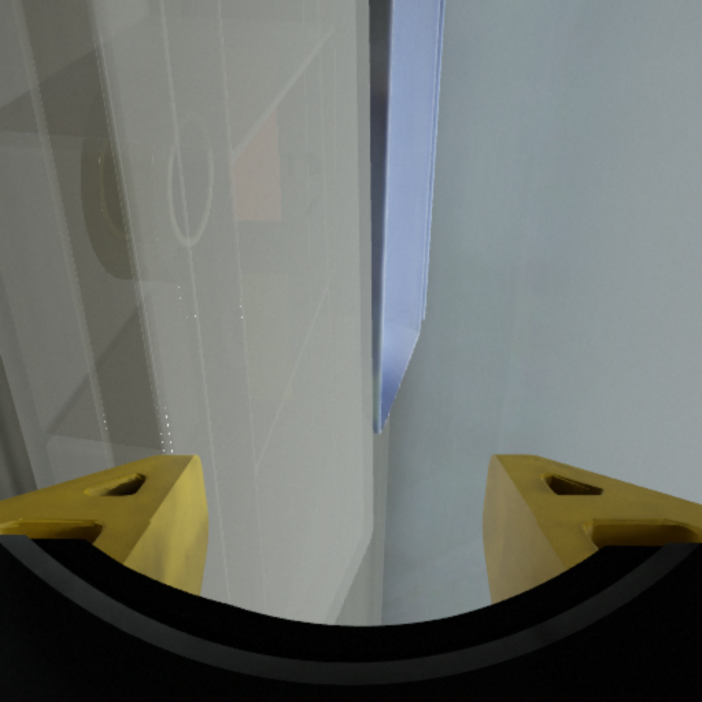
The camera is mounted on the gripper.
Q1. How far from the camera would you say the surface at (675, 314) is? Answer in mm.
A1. It's about 1019mm away.

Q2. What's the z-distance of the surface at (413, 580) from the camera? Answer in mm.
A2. Looks like 1354mm.

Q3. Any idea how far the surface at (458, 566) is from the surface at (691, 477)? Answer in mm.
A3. They're about 378mm apart.

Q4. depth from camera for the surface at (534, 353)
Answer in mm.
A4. Close to 1082mm.

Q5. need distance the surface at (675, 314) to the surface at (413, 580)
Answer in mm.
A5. Around 605mm, point to point.

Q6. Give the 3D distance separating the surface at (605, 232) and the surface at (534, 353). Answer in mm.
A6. I get 185mm.

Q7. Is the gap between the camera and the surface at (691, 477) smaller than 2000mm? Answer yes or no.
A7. yes

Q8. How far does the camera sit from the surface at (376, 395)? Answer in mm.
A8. Somewhere near 298mm.

